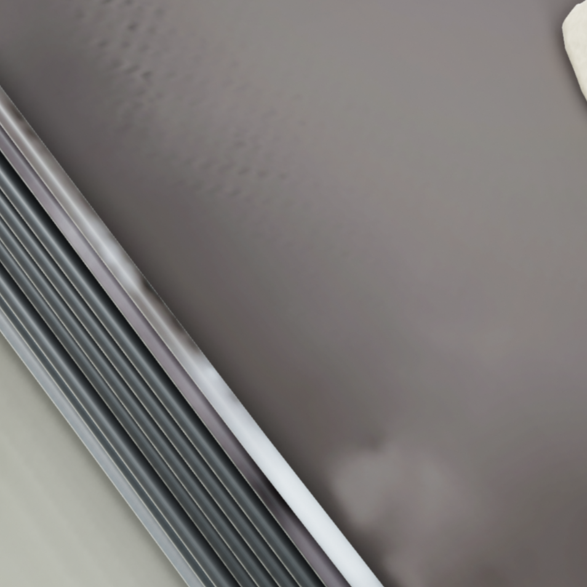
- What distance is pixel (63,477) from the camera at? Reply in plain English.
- The depth is 753 millimetres.
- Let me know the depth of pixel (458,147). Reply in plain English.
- Depth: 746 millimetres.
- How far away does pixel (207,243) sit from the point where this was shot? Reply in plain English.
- 704 millimetres, roughly.
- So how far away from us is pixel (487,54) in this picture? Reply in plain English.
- The depth is 772 millimetres.
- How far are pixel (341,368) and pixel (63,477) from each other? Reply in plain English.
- Straight line: 114 millimetres.
